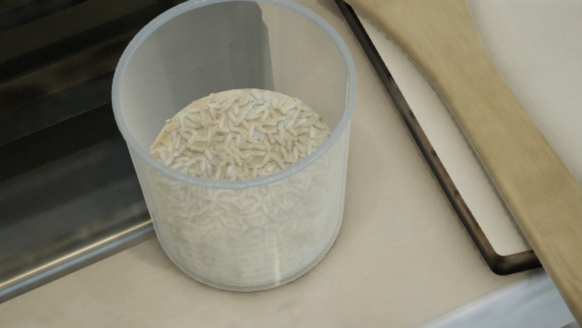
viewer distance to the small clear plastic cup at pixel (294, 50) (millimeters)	451
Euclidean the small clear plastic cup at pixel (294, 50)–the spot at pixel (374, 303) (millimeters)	80
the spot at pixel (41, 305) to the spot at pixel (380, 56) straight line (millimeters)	139
